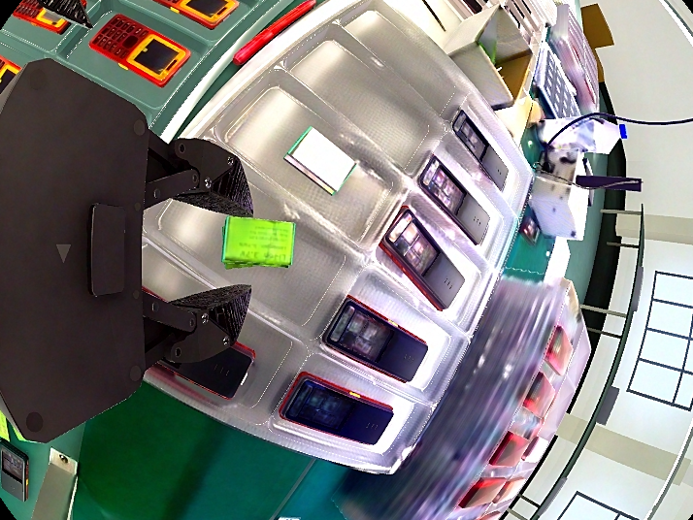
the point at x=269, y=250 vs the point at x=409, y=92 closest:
the point at x=269, y=250
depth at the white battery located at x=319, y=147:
244 mm
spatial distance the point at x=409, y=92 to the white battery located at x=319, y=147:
130 mm
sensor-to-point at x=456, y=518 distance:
281 mm
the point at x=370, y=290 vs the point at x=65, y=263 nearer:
the point at x=65, y=263
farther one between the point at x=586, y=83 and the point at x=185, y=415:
the point at x=586, y=83
